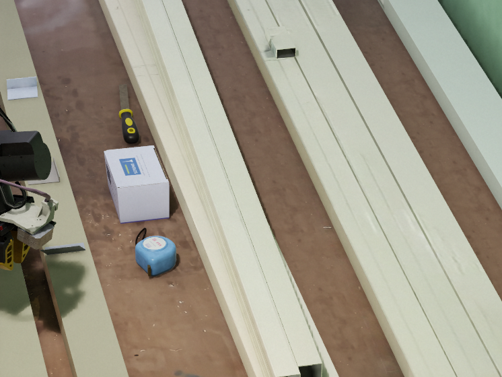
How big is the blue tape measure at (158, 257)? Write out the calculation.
Actual size ~ 7.2 cm
Endpoints: (135, 246), (174, 265)
Apparent size = sqrt((174 - 135)**2 + (265 - 246)**2) = 43 px
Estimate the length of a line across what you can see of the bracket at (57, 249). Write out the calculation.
Actual size ~ 7.5 cm
Endpoints: (41, 251), (84, 246)
Apparent size = sqrt((84 - 41)**2 + (251 - 246)**2) = 43 px
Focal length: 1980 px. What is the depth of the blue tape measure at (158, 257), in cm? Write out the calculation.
Depth = focal length * actual size / apparent size = 1980 * 7.2 / 43 = 331.5 cm
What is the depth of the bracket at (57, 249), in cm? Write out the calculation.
Depth = focal length * actual size / apparent size = 1980 * 7.5 / 43 = 345.3 cm
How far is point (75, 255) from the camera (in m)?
3.279
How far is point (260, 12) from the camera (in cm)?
404.3
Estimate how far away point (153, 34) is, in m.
3.823
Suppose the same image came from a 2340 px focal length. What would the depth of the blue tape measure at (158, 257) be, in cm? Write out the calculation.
Depth = focal length * actual size / apparent size = 2340 * 7.2 / 43 = 391.8 cm
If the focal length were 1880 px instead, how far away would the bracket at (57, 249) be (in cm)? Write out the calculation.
Depth = focal length * actual size / apparent size = 1880 * 7.5 / 43 = 327.9 cm
